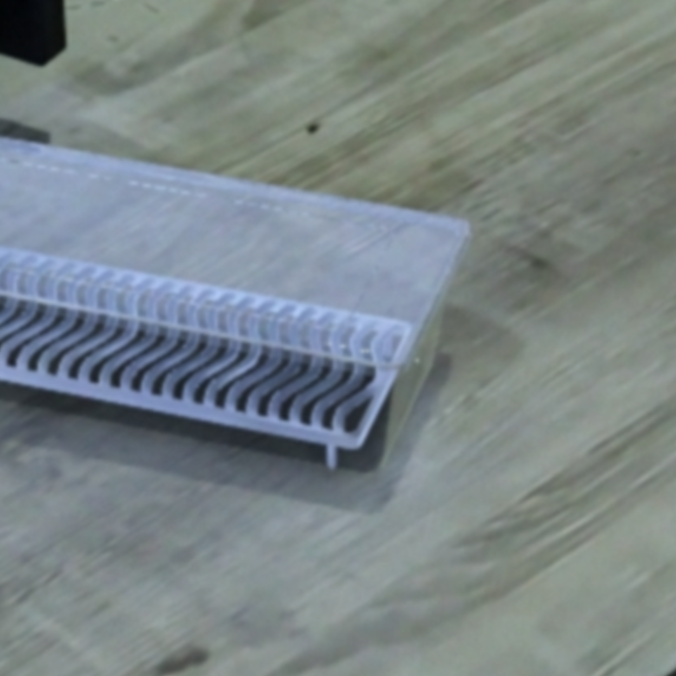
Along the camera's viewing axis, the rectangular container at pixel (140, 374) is 1.15 meters out.
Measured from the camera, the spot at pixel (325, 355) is 1.10 meters away.
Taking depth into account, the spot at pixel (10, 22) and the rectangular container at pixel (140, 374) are 0.24 meters apart.
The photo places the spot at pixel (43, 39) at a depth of 1.31 meters.
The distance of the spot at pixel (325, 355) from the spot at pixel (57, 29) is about 0.29 meters.
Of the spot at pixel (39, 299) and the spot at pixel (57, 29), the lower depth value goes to the spot at pixel (39, 299).
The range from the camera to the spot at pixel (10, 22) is 1.31 meters.
